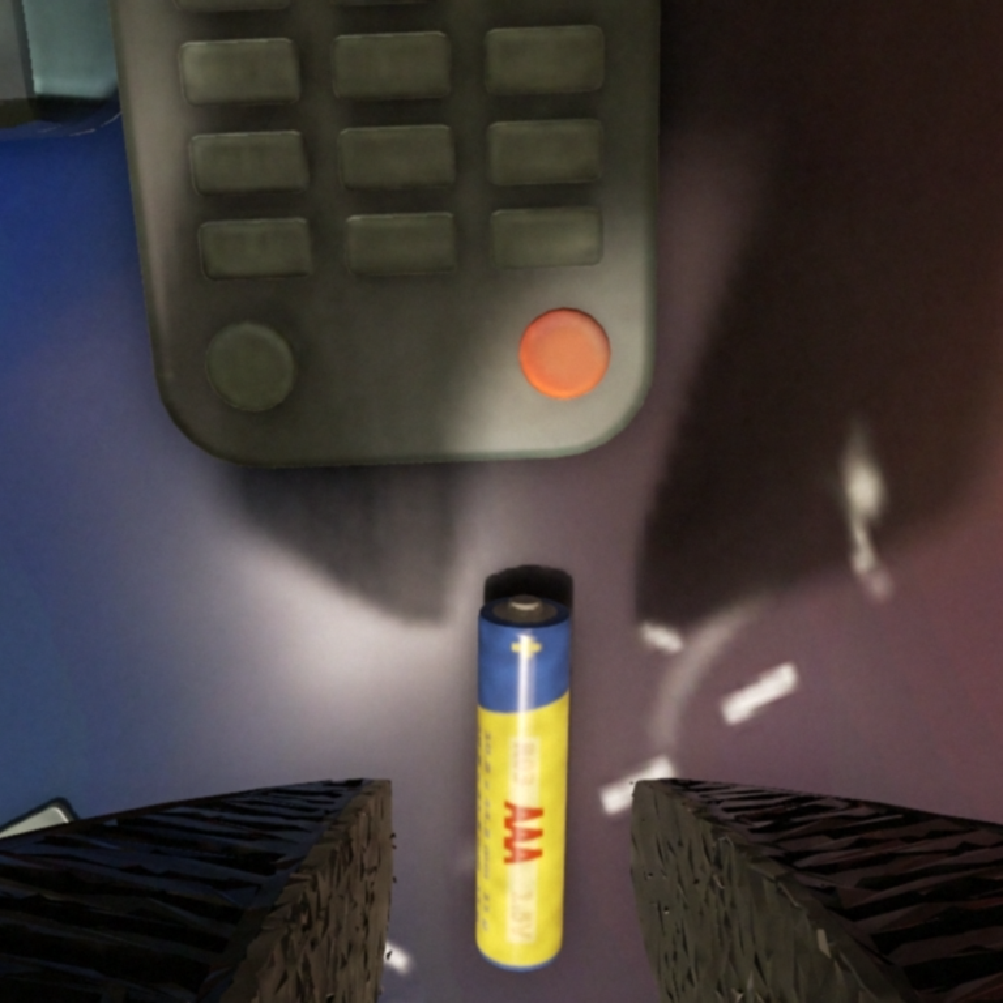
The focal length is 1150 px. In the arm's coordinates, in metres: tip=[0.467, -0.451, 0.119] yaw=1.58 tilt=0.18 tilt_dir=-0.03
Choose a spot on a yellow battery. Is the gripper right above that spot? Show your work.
Yellow battery: at (511, 891)
Where the gripper would land: (505, 724)
Gap right in the picture ≈ 0.001 m
Gap up in the picture ≈ -0.021 m
Picture right, in the arm's axes = (cos(yaw), sin(yaw)) = (cos(1.58), sin(1.58)) = (-0.009, 1.000)
Picture up, in the arm's axes = (-sin(yaw), cos(yaw)) = (-1.000, -0.009)
Move = gap right * picture right + gap up * picture up = 0.001 * (-0.009, 1.000) + (-0.021) * (-1.000, -0.009) = (0.021, 0.001) m
Goal = tip + move = (0.467, -0.451) + (0.021, 0.001) = (0.488, -0.450) m
Length of the move = sqrt(0.021^2 + 0.001^2) = 0.021 m
Lined up (within 0.02 m)? 0.021 >= 0.02, so no
